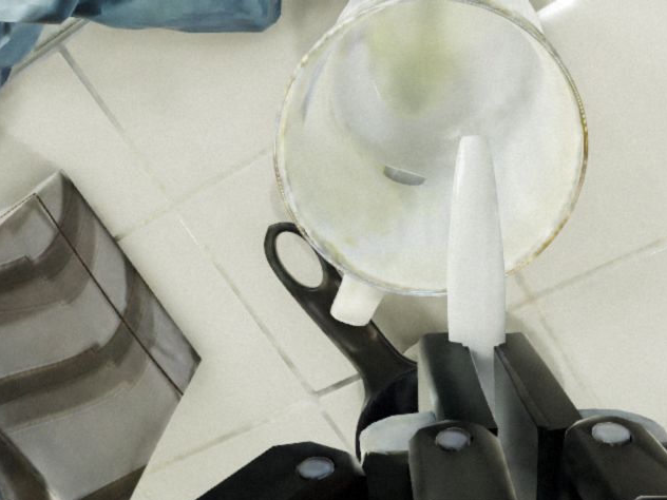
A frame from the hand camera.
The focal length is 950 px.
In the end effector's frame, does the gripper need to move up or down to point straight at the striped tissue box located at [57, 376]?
down
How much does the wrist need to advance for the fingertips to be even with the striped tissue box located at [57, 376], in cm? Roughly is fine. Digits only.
17
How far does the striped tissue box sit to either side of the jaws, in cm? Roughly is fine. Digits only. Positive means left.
12
